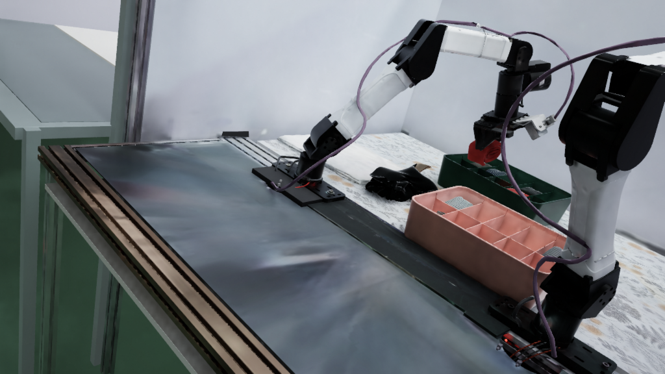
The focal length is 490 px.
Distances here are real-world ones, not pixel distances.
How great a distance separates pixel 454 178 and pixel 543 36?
0.42 metres

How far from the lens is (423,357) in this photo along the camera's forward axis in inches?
27.53

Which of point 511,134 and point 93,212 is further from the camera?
point 511,134

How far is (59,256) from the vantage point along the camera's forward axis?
3.681 ft

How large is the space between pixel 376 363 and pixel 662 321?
26.75 inches

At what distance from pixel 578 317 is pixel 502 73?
2.105 feet

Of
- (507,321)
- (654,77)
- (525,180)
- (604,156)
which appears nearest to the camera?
(654,77)

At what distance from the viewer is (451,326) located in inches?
30.95

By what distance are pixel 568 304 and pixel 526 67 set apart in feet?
1.98

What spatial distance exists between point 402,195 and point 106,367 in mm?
998

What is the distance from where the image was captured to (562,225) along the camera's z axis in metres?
1.36

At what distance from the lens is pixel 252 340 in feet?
2.12

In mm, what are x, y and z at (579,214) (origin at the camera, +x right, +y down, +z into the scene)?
(349, 39, 694)

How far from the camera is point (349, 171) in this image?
4.177 ft

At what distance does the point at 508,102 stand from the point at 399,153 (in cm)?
47.3

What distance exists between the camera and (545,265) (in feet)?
3.12

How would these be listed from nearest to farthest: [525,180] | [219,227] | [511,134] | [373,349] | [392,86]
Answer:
1. [373,349]
2. [219,227]
3. [392,86]
4. [511,134]
5. [525,180]

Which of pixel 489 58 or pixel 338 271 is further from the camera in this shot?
pixel 489 58

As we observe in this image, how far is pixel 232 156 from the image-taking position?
3.995 ft

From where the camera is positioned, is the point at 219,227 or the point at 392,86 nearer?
the point at 219,227

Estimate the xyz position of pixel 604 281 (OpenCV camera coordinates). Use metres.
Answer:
(0.409, 0.142, 0.739)

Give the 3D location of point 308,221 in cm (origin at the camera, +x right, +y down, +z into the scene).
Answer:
(-4.8, 7.0, 100.1)

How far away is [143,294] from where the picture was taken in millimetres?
783
